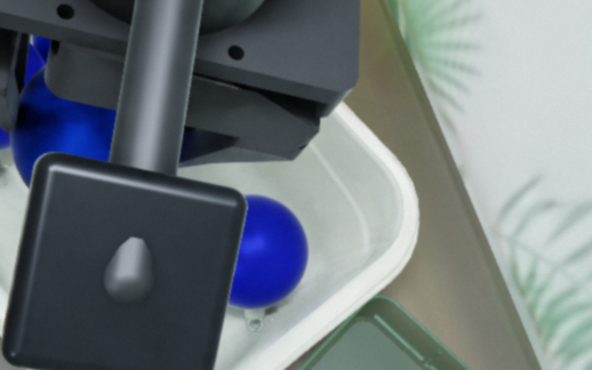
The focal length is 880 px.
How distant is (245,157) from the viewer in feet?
0.823

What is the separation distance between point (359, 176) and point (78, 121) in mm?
141

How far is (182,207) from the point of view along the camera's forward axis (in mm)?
167

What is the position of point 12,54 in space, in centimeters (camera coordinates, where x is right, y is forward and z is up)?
(-7.1, 21.9, 3.3)

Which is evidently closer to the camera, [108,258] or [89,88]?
[108,258]

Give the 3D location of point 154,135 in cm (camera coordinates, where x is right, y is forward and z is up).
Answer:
(-2.7, 17.0, 1.0)

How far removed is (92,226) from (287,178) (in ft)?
0.801

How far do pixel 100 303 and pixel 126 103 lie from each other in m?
0.040

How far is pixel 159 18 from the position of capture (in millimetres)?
176

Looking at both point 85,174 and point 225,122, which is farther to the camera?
point 225,122

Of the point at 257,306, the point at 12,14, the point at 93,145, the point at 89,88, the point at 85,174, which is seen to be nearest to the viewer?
the point at 85,174

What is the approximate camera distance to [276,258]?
357 mm

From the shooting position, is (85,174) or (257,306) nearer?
(85,174)

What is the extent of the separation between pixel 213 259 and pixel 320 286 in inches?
8.35

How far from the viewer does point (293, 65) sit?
21.2 centimetres

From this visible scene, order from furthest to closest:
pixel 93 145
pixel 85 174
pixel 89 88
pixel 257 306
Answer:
1. pixel 257 306
2. pixel 93 145
3. pixel 89 88
4. pixel 85 174

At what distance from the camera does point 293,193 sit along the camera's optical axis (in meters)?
0.404

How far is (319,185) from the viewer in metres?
0.390

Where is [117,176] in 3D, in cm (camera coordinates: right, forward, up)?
(-3.3, 16.3, 0.2)

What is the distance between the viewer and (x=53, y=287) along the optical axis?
0.524 ft

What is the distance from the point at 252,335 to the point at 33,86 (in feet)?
0.538

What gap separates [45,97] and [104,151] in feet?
0.083

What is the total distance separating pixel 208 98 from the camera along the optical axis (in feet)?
0.727
